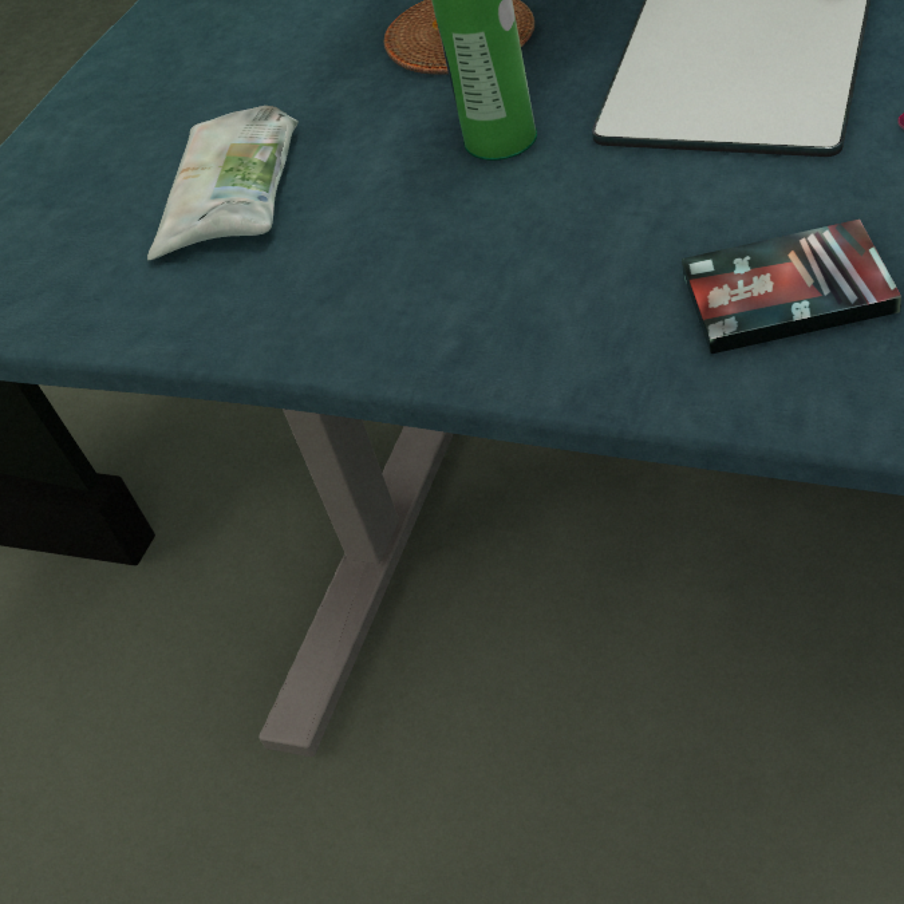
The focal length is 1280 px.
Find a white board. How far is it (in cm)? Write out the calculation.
Pixel: (690, 40)
Edge pixels: (622, 54), (858, 66)
Size in pixels = sqrt((858 - 622)^2 + (66 - 54)^2) = 236 px
Real size: about 22.8 cm
Depth = focal length * real size / size in pixels = 1280 * 22.8 / 236 = 123.7 cm
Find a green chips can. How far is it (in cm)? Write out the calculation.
Pixel: (458, 2)
Edge pixels: (444, 57), (519, 42)
Size in pixels = sqrt((519 - 444)^2 + (57 - 42)^2) = 76 px
Real size: about 6.6 cm
Depth = focal length * real size / size in pixels = 1280 * 6.6 / 76 = 111.2 cm
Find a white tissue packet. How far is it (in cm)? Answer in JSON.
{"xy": [227, 149], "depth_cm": 117.7}
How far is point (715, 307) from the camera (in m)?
0.976
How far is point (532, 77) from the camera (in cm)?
126.2
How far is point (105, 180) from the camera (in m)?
1.222
